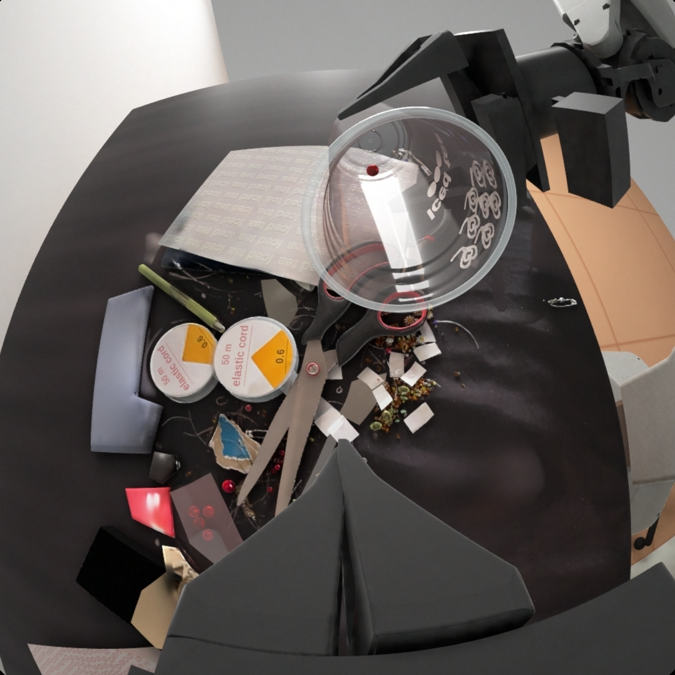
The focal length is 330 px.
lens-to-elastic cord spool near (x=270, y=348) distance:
9.4 in
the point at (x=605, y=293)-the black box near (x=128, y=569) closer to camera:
The black box near (x=128, y=569)
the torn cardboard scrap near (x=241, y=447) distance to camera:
8.6 in
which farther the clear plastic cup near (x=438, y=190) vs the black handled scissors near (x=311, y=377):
The black handled scissors
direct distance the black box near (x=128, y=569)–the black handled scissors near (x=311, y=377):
8.2 in
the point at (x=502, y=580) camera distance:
1.1 in
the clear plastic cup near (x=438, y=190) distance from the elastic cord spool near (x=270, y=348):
6.2 in
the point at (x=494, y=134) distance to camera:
5.4 in
